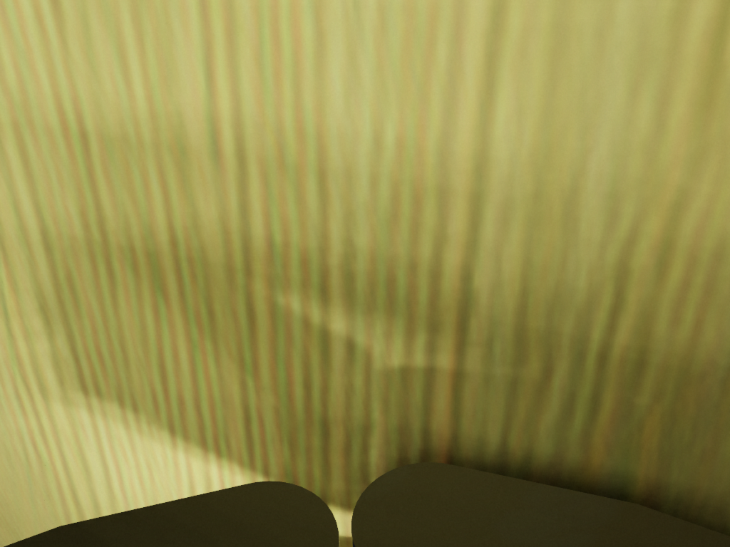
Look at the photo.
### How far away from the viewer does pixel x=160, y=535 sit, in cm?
10.7 cm, roughly.

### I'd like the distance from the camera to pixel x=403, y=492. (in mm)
Depth: 112 mm.

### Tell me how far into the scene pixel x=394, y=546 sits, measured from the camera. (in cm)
Around 10.3 cm.

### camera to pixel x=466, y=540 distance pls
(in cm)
It's about 10.4 cm away.

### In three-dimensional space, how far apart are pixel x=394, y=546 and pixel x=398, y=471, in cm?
Roughly 1.5 cm in a straight line.

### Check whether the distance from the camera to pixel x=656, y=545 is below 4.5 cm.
nope

